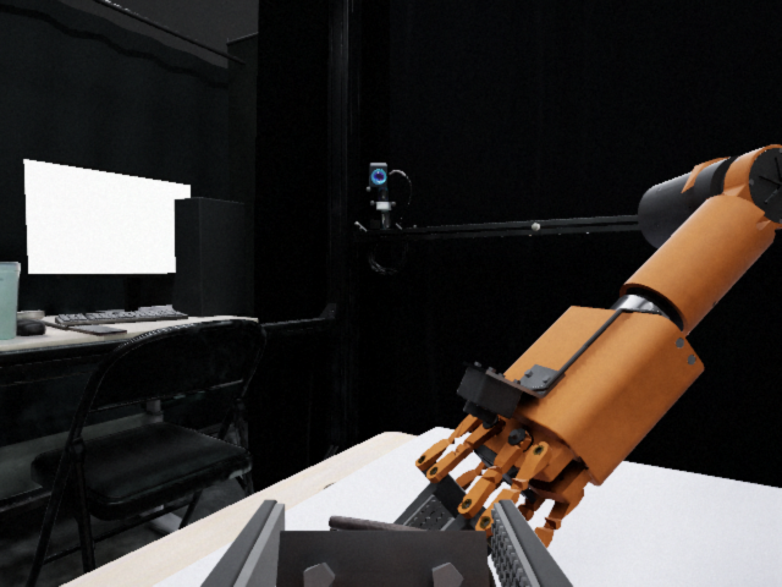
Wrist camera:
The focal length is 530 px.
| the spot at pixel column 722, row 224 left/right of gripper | right |
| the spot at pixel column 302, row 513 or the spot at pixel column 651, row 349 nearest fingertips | the spot at pixel column 651, row 349 |
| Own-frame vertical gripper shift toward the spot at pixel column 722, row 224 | up |
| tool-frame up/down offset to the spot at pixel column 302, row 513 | down by 16.9 centimeters |
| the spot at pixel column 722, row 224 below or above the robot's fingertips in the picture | above |
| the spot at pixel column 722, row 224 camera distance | 29.7 centimeters |
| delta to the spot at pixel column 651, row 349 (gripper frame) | right by 12.7 centimeters, then up by 5.3 centimeters, then forward by 6.3 centimeters |
